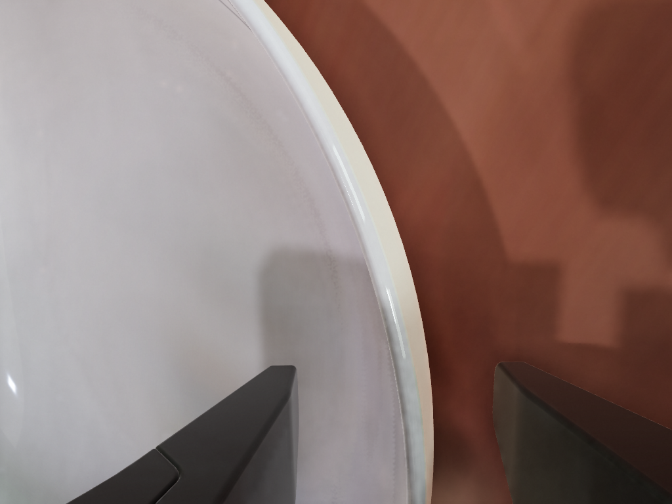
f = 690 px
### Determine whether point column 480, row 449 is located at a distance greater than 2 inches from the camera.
yes

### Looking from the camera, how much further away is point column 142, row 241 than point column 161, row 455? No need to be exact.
4 inches

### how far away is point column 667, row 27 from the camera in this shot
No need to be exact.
4 inches

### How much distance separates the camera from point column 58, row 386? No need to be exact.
8 inches

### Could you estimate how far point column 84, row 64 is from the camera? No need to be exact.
6 inches

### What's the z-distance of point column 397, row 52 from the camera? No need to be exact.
5 inches

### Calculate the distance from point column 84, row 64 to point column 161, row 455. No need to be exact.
5 inches

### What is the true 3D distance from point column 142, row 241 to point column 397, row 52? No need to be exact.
3 inches

